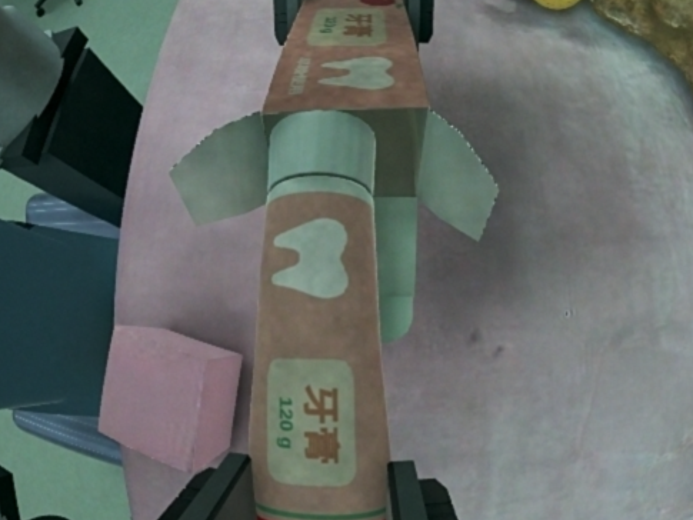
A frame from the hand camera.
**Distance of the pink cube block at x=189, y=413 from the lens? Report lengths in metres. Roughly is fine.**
About 0.19 m.

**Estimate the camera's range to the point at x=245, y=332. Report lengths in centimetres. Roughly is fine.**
About 26 cm.

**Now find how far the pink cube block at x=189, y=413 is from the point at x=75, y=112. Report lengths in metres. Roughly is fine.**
About 0.37 m.

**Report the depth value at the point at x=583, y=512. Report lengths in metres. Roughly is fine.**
About 0.21 m.

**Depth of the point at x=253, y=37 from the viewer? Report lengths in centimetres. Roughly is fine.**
About 31 cm.

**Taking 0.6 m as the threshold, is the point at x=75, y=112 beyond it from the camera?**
No.

